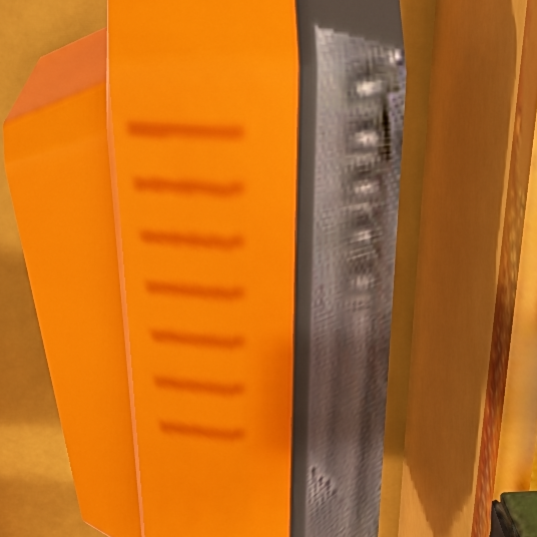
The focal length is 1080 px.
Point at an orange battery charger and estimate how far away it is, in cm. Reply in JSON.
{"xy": [245, 183], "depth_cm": 18.0}
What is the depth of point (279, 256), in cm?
18.5
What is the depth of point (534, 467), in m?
0.223
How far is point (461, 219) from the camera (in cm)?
24.0
